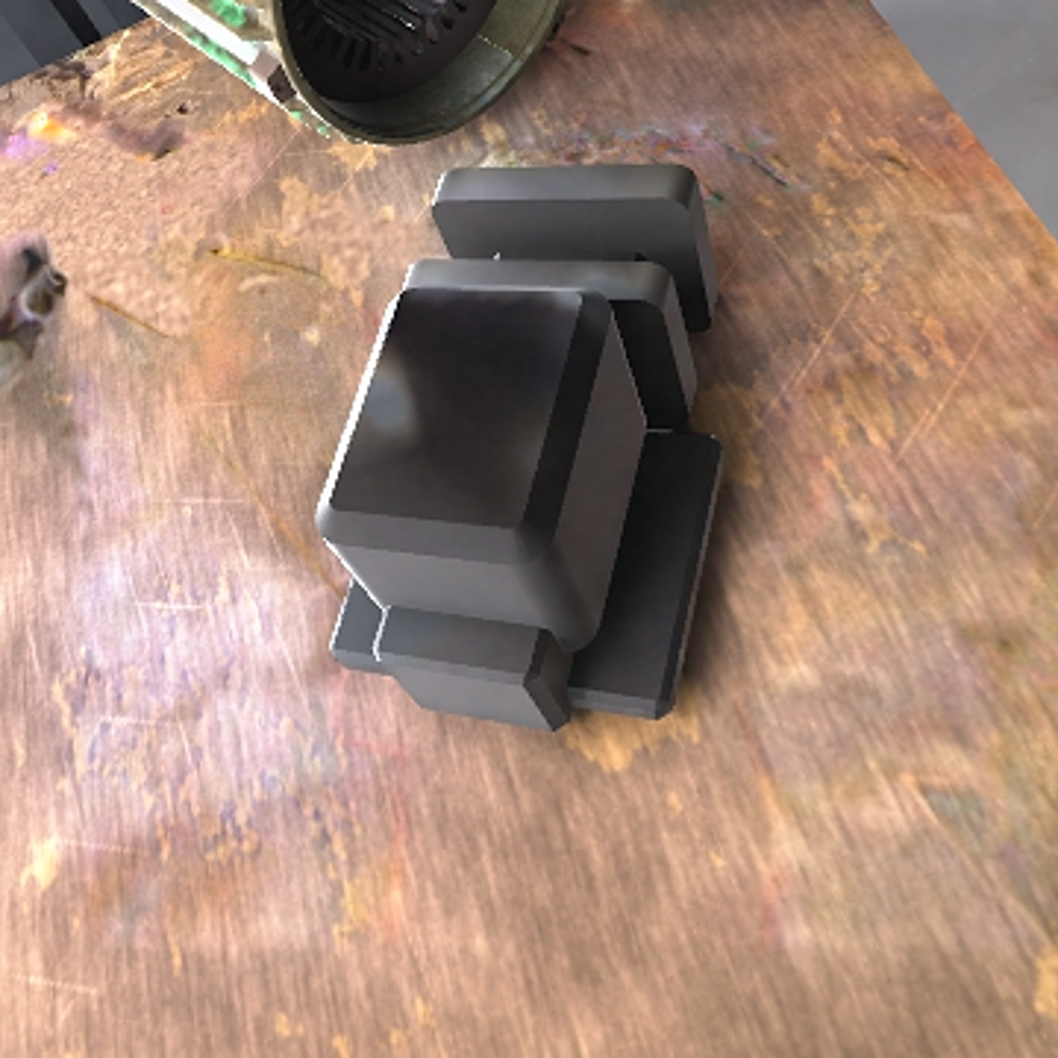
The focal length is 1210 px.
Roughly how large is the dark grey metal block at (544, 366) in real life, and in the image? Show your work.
Real size ≈ 20.2 cm
Endpoints: (473, 716), (586, 164)
Size in the image = √((586 - 473)² + (716 - 164)²) = 563 px
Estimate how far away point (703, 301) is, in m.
0.469
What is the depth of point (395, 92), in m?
0.591
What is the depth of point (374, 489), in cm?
37.3
